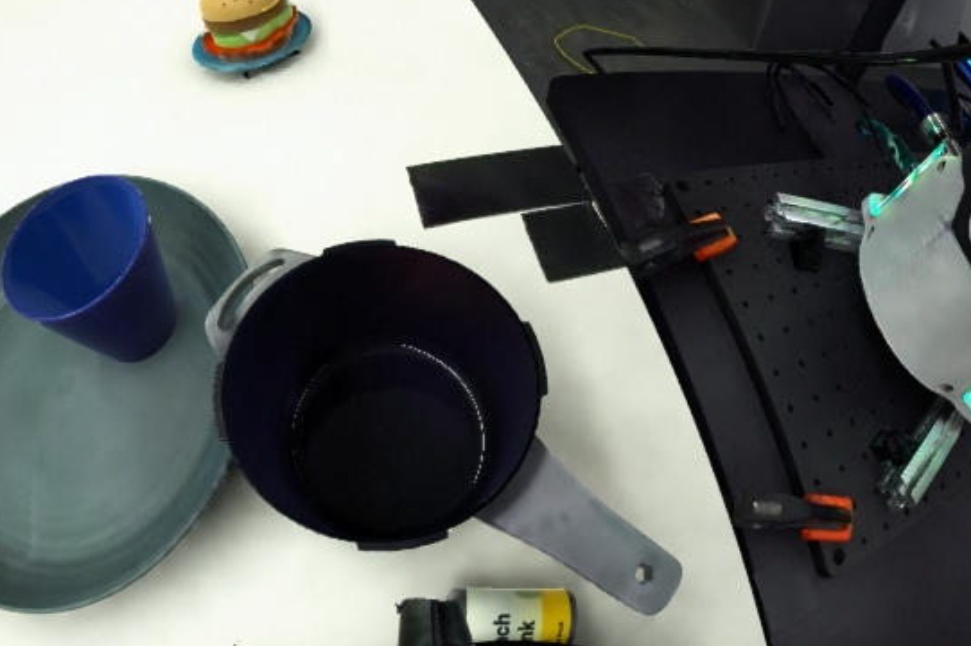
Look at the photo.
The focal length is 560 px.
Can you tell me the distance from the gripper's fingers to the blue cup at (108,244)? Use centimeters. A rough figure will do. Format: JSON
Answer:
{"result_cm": 25}
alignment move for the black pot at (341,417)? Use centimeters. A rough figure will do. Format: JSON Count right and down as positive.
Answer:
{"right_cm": -4, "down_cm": -5}
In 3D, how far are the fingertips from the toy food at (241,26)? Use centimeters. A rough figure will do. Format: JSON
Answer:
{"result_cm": 40}
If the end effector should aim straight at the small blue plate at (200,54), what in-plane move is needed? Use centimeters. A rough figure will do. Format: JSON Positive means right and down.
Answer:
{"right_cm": -17, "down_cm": -32}
